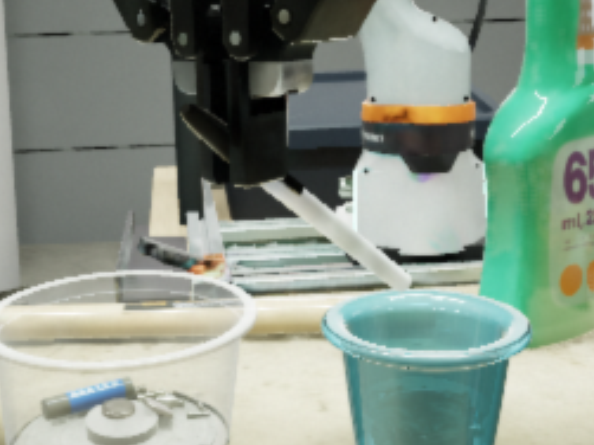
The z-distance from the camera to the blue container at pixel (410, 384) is 33 centimetres.
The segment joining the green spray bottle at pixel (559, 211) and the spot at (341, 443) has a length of 19 centimetres.
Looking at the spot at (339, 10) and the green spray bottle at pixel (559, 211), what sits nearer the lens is the spot at (339, 10).
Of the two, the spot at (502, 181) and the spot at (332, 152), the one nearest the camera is the spot at (502, 181).
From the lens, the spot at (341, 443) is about 38 centimetres away.
